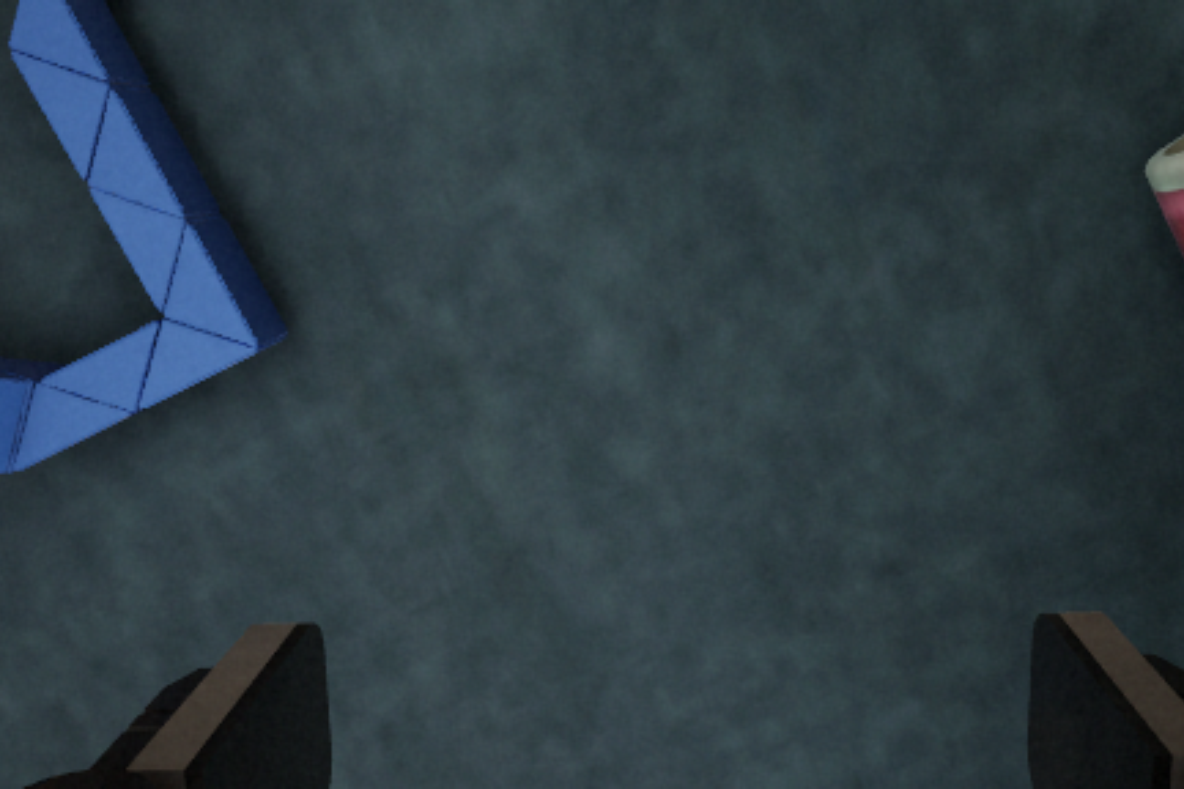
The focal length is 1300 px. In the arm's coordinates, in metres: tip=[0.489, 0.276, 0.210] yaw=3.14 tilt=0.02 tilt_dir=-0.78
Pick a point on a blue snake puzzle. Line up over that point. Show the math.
Blue snake puzzle: at (206, 310)
Going straight down, the gripper lands at: (685, 393)
Offset right in the image: about -0.111 m
Offset up in the image: about 0.026 m
Image right, in the arm's axes = (cos(yaw), sin(yaw)) = (cos(3.14), sin(3.14)) = (-1.000, 0.002)
Image up, in the arm's axes = (-sin(yaw), cos(yaw)) = (-0.002, -1.000)
Move = offset right * image right + offset up * image up = -0.111 * (-1.000, 0.002) + 0.026 * (-0.002, -1.000) = (0.111, -0.026) m
Goal = tip + move = (0.489, 0.276) + (0.111, -0.026) = (0.600, 0.250) m
Distance to move = sqrt(0.111^2 + (-0.026)^2) = 0.114 m
Lined up before the move (within 0.02 m)? 0.114 >= 0.02, so no
